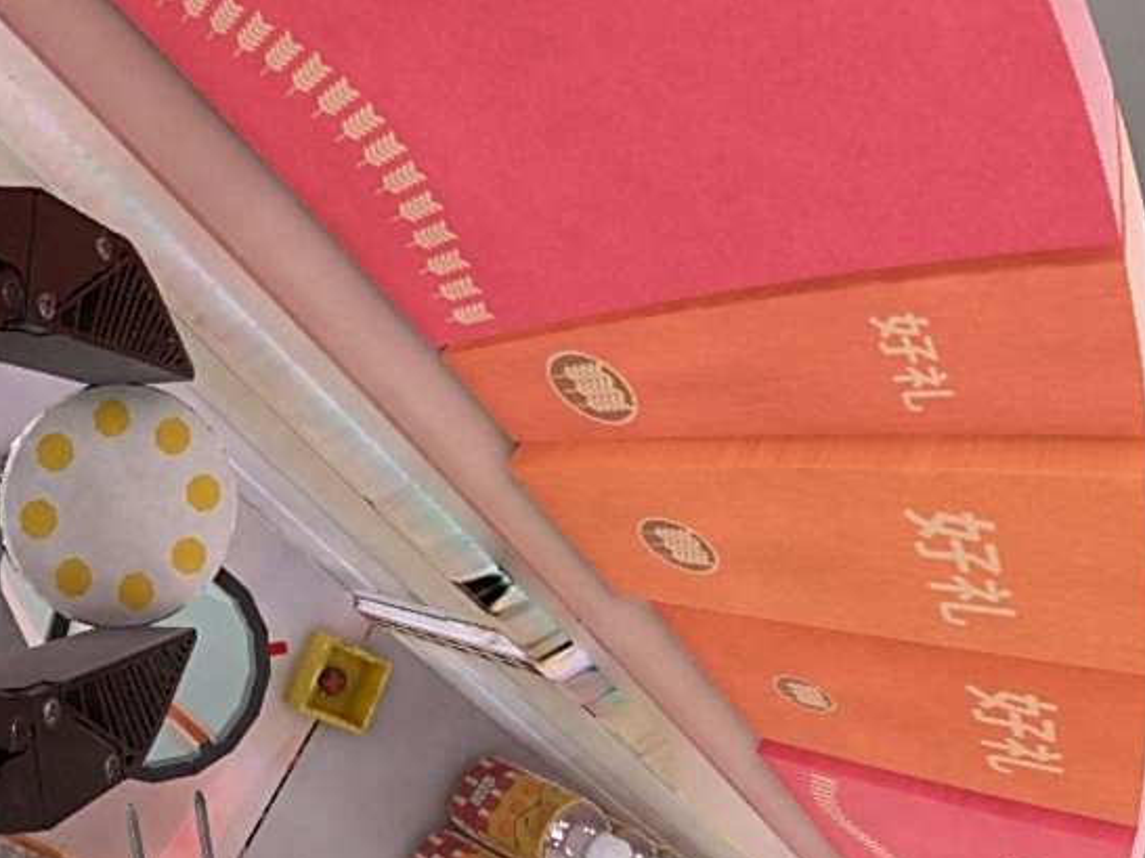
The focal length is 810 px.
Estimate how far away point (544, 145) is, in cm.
26.0
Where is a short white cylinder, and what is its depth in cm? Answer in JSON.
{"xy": [118, 462], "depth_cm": 18.0}
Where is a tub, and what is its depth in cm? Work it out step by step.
Location: (319, 649)
Opposite edges: (295, 665), (377, 699)
Size in the image = sqrt((377 - 295)^2 + (699 - 665)^2) = 89 px
Real size ≈ 6.8 cm
Distance = focal length * real size / size in the image = 810 * 6.8 / 89 = 61.9 cm
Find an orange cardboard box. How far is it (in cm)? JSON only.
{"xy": [852, 523], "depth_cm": 31.1}
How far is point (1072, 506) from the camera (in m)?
0.22
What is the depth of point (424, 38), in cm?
24.4
